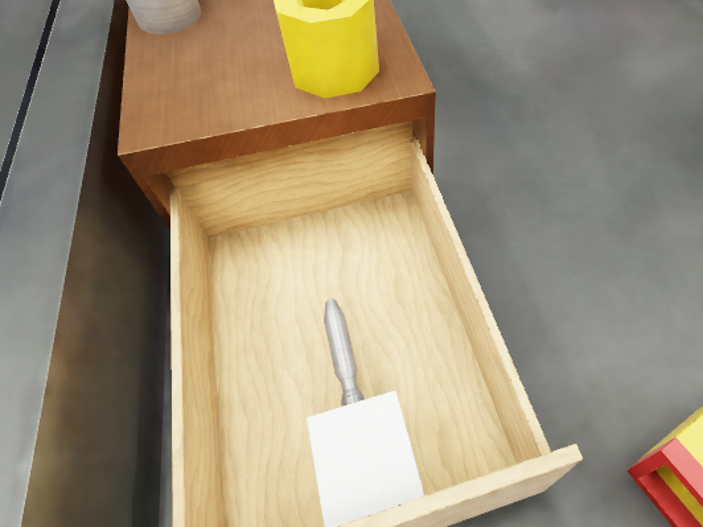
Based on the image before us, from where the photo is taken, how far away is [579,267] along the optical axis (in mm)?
217

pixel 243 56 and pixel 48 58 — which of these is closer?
pixel 243 56

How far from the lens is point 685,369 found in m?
0.188

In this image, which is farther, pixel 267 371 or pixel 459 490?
pixel 267 371

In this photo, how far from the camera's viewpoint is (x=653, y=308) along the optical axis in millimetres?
203

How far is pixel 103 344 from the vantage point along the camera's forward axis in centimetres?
17.5

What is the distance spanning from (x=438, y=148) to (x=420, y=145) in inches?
2.45

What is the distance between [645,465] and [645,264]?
9.4 centimetres

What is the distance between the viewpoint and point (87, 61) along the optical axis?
21.8cm

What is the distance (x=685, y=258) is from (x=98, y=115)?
256 millimetres

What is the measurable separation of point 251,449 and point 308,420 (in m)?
0.039

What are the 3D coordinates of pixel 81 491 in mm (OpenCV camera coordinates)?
(-68, 59, 150)

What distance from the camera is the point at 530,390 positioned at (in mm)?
193

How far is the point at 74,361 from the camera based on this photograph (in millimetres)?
157

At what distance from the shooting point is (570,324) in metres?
0.204

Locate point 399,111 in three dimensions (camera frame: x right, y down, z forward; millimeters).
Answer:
(20, -57, 180)
